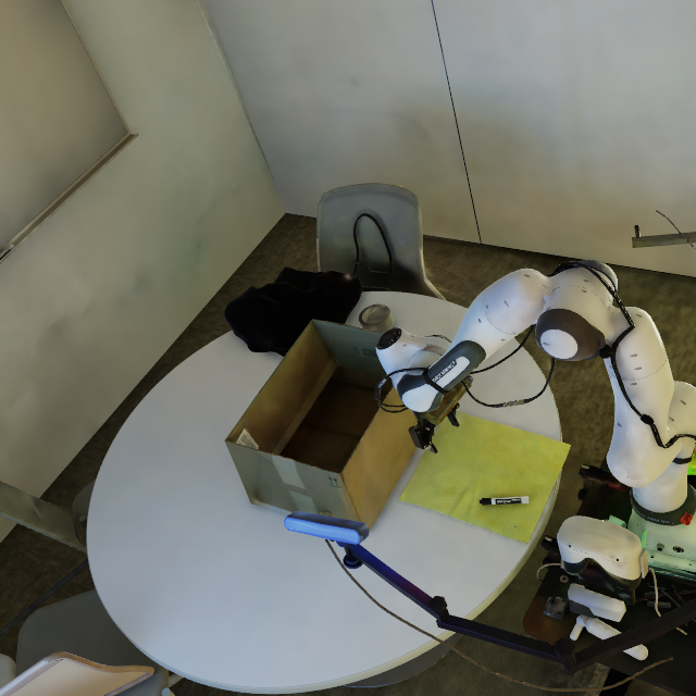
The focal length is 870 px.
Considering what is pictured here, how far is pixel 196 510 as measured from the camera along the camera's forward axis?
2.430 m

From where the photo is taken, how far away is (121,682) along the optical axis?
2324 mm

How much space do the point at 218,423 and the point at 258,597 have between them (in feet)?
2.136

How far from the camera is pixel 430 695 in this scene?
2.623m

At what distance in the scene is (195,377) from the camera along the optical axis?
2844mm

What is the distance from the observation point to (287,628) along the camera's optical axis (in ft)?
6.844

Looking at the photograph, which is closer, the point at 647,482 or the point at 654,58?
the point at 647,482

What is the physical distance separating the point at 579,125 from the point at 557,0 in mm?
503

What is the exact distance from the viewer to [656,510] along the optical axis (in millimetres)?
1817

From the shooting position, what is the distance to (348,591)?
2.115 meters

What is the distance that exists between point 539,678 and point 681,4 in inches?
85.95

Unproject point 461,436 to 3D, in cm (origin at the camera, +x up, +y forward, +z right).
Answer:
(-24.1, 236.0, 30.9)

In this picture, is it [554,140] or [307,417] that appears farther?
[554,140]

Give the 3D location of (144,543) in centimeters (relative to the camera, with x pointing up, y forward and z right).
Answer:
(-53.8, 239.5, -56.2)

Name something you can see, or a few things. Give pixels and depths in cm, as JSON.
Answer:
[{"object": "yellow cloth", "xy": [505, 462], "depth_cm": 226.3}, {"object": "black clothing", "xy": [270, 323], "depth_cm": 282.3}, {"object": "headset", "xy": [614, 560], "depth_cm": 172.9}, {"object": "controller", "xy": [597, 605], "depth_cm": 184.2}]

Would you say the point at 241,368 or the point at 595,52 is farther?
the point at 595,52

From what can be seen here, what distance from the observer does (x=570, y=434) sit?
10.452 ft

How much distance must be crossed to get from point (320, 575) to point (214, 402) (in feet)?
2.534
